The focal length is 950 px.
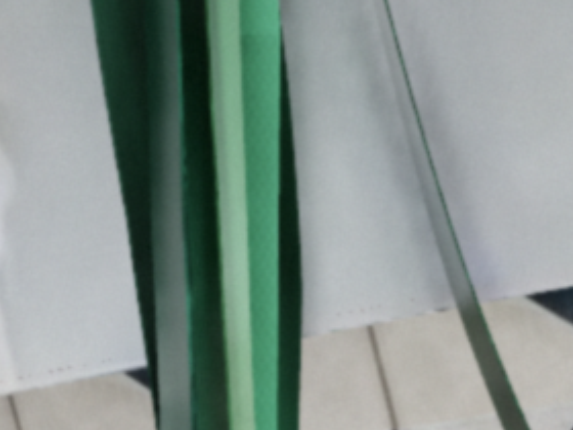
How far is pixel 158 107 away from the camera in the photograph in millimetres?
143

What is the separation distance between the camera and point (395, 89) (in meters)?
0.210

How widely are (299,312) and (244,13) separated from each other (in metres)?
0.082

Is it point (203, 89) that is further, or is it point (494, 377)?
point (494, 377)

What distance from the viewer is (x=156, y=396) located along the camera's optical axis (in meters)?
0.142

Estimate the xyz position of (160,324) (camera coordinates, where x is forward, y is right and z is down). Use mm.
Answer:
(140, -19, 16)

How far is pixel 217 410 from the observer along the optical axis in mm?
140

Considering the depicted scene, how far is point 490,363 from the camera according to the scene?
0.675 ft

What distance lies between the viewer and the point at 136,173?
0.149 metres

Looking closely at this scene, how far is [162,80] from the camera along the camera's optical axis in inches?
5.57

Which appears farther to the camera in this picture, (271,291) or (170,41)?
(271,291)

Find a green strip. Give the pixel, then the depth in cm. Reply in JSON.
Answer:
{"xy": [168, 273], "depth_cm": 13.6}

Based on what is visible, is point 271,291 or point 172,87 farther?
point 271,291

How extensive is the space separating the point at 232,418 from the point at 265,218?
0.135 feet

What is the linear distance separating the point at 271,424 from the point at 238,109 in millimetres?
55

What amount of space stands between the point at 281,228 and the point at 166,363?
0.286 ft

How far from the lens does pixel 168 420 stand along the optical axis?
135mm

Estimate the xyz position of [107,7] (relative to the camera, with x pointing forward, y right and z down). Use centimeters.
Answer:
(15.1, -2.8, -3.3)
